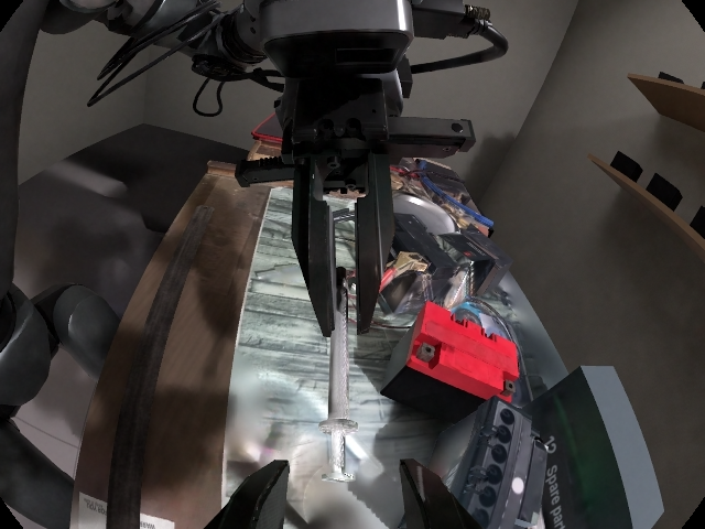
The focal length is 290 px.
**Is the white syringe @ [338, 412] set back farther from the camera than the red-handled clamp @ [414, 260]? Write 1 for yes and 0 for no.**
0

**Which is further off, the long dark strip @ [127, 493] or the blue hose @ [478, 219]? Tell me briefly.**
The blue hose sits farther back.

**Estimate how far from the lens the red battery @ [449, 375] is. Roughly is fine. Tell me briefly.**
Close to 9 in.

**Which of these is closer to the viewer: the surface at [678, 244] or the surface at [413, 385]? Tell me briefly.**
The surface at [413, 385].

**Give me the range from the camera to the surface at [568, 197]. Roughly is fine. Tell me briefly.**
47 in or so.

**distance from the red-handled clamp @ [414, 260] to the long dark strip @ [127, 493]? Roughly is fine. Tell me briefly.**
Estimated: 14 in.

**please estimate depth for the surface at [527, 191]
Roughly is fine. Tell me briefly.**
The camera is 64 in from the surface at [527, 191].

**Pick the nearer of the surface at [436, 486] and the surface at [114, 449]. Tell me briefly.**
That's the surface at [436, 486].

